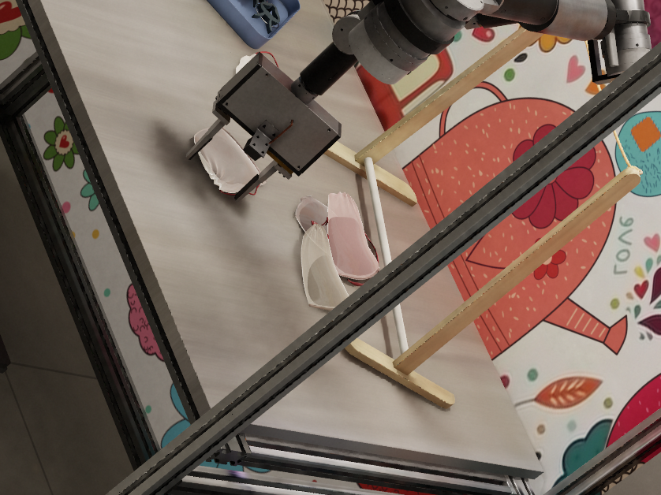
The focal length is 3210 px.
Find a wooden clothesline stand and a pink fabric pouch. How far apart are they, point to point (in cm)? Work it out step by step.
Wooden clothesline stand: at (401, 374), depth ≈ 439.8 cm
Pink fabric pouch: at (360, 258), depth ≈ 449.8 cm
Difference in the image plane ≈ 16.7 cm
Depth difference = 449.8 − 439.8 = 10.0 cm
Distance = √(difference in the image plane² + depth difference²) = √(16.7² + 10.0²) = 19.5 cm
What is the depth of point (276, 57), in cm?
473.7
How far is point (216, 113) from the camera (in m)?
4.30
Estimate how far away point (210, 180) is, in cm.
436.9
